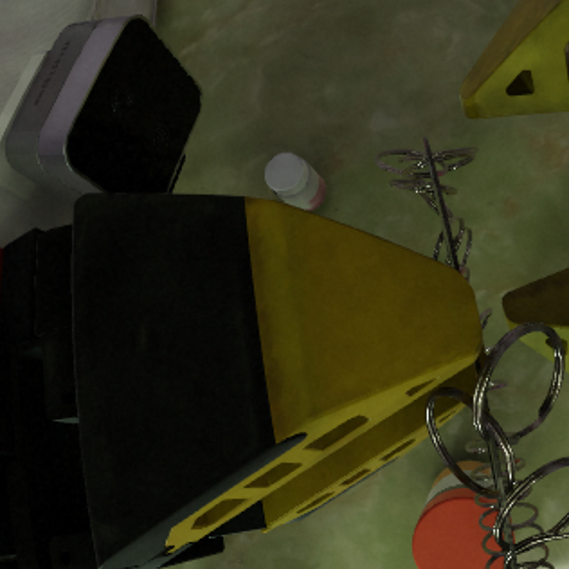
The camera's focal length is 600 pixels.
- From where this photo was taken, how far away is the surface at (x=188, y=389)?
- 0.081 m.
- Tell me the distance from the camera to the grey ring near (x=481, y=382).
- 0.089 m.
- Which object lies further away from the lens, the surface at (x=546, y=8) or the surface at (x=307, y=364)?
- The surface at (x=546, y=8).
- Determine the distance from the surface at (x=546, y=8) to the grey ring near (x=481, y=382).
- 0.071 m.
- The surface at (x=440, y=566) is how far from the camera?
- 0.257 m.
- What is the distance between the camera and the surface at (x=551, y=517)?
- 0.337 m.
